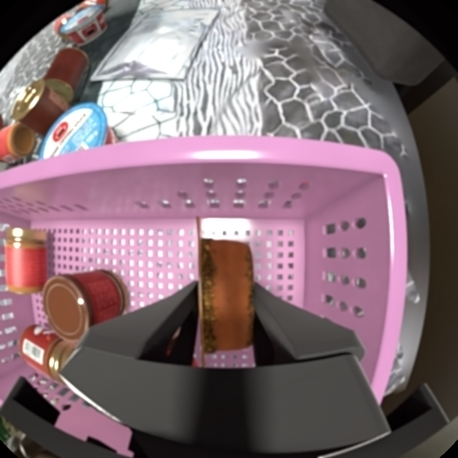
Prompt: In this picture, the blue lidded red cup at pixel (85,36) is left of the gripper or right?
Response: Confirmed: left.

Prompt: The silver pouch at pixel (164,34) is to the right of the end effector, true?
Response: Nope

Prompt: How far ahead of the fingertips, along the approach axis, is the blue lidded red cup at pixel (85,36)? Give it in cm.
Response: Around 18.4 centimetres forward.

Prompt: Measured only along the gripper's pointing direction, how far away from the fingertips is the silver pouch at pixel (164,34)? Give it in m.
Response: 0.152 metres along the approach axis.

